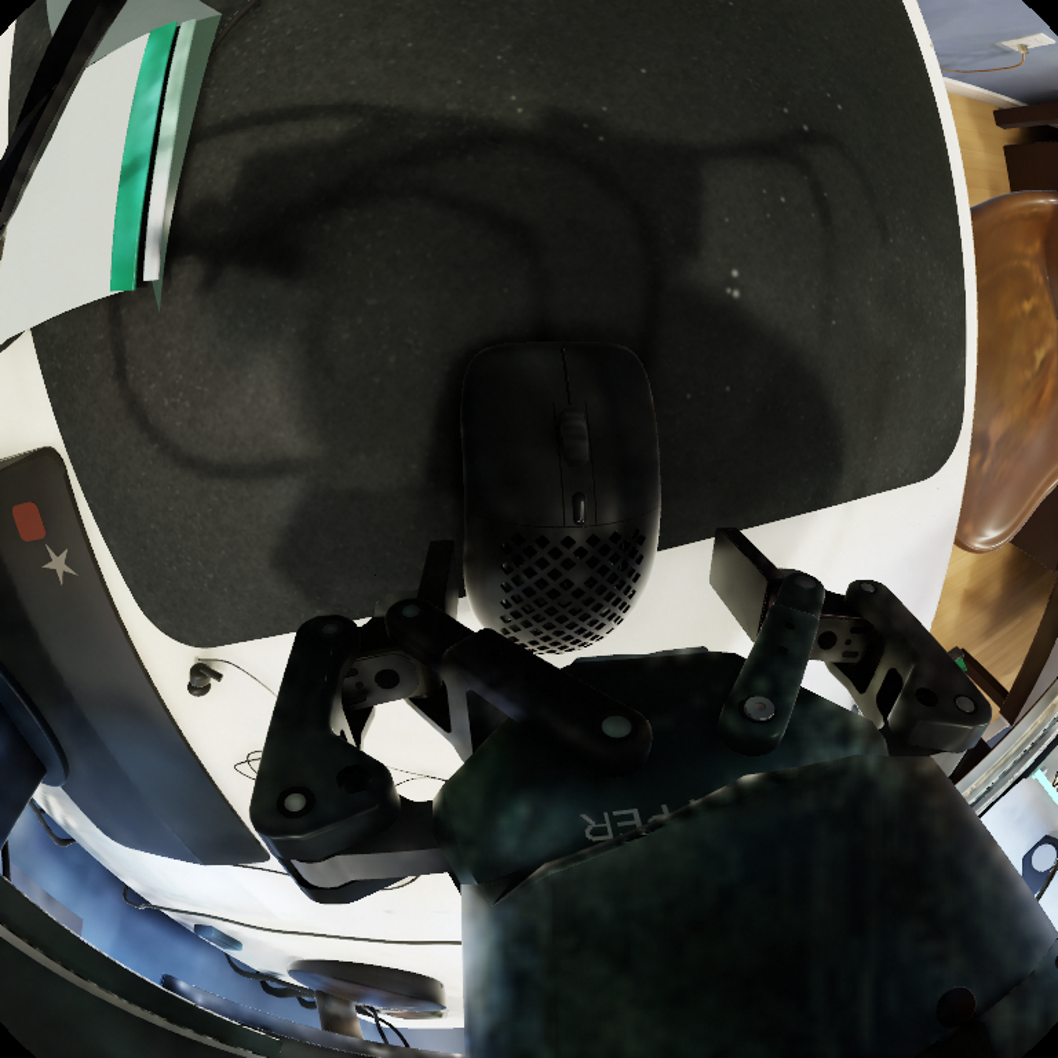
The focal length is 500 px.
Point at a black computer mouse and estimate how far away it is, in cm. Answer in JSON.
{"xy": [586, 535], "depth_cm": 14.2}
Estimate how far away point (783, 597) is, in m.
0.111
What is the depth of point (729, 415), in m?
0.168
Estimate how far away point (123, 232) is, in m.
0.105
